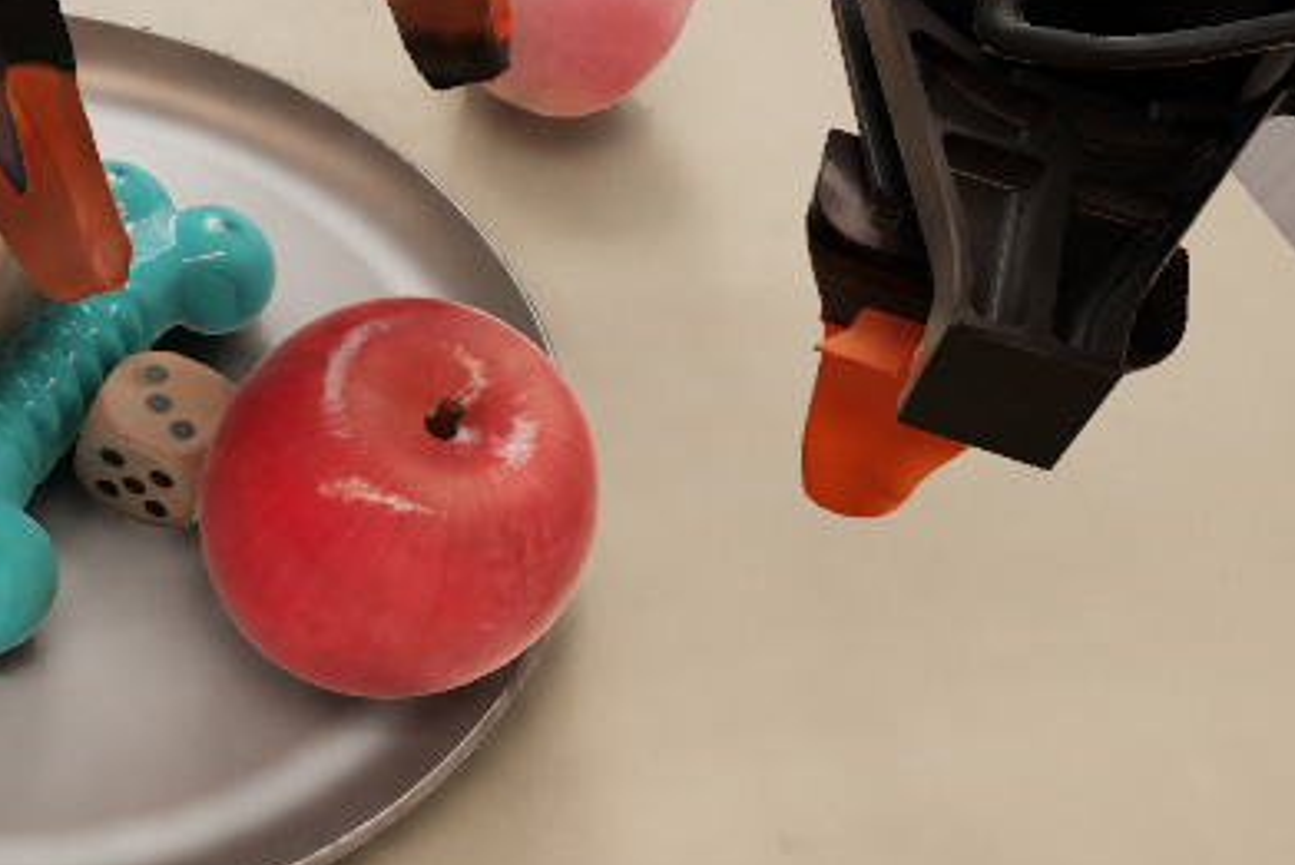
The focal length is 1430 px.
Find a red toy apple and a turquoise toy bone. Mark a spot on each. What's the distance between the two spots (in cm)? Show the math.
Red toy apple: at (339, 515), depth ~ 25.5 cm
Turquoise toy bone: at (220, 266), depth ~ 33.8 cm
Offset across the image ~ 6.3 cm
Depth offset = 33.8 - 25.5 = 8.3 cm
Total distance = sqrt(offset across the image**2 + depth offset**2) = sqrt(6.3**2 + 8.3**2) = 10.4 cm
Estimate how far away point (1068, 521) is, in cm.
40.9
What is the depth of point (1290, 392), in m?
0.48
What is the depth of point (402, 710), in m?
0.31
